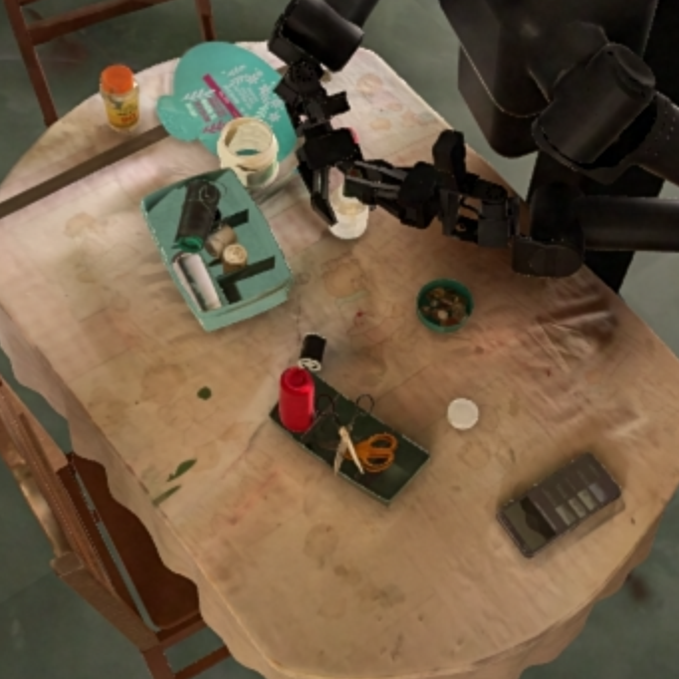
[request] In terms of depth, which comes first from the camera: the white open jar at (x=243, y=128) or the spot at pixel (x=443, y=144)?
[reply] the spot at pixel (x=443, y=144)
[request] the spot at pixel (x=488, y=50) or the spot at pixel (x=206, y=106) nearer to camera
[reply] the spot at pixel (x=488, y=50)
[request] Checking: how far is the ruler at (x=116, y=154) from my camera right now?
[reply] 1.87 m
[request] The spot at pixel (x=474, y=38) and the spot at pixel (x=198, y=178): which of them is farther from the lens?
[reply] the spot at pixel (x=198, y=178)
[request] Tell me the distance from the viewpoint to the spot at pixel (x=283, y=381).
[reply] 1.55 m
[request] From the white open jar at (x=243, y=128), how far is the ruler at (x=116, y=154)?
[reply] 0.21 m
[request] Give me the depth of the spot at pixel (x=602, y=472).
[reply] 1.61 m
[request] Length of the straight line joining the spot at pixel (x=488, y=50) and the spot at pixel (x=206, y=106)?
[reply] 0.60 m
